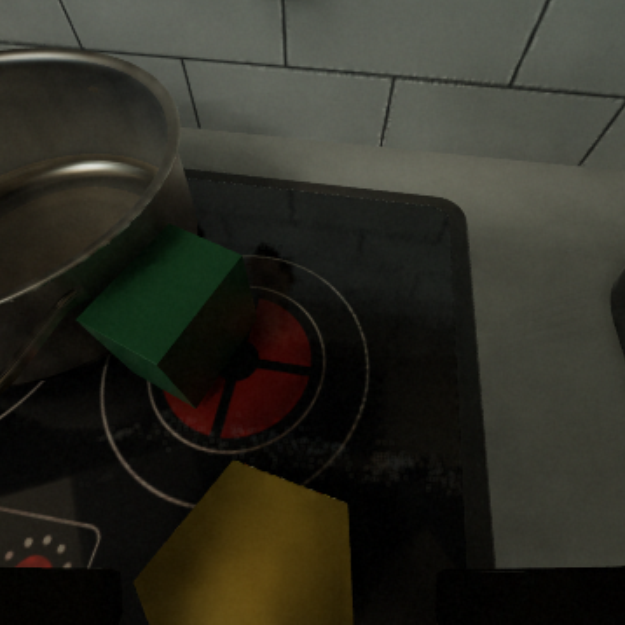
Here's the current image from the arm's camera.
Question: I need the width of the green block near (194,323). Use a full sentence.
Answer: The physical width of the green block near (194,323) comes out to 4.4 cm.

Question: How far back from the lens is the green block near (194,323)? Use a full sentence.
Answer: In this image, the depth of the green block near (194,323) is roughly 9.9 cm.

